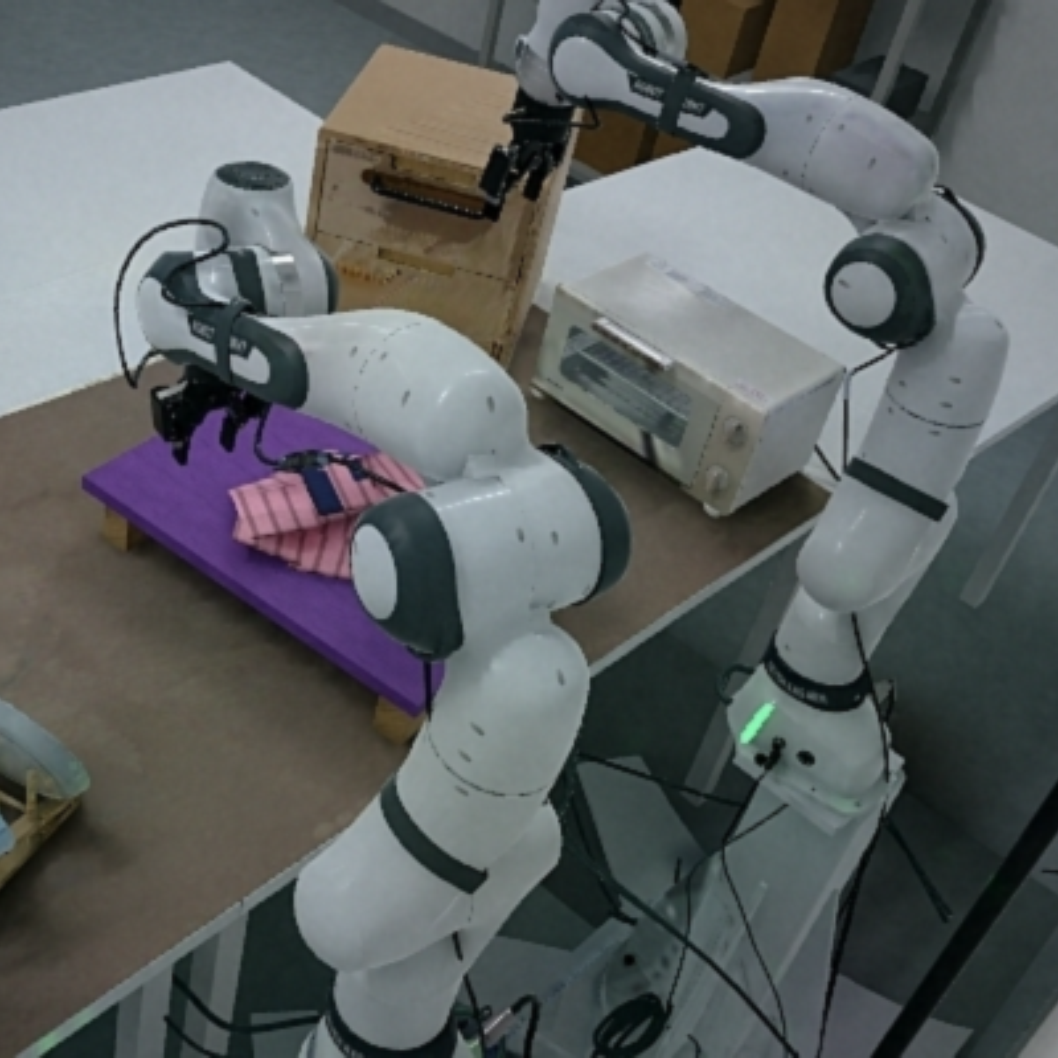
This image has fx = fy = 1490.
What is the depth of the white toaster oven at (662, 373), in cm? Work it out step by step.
Physical span ≈ 42.5 cm
Edges: (550, 308), (808, 458)
Apparent span = √((808 − 550)² + (458 − 308)²) = 298 px
Depth = focal length × physical span ÷ apparent span = 1490 × 42.5 ÷ 298 = 212.5 cm
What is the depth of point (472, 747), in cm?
108.0
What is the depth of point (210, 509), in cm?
177.0
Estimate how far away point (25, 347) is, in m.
2.140
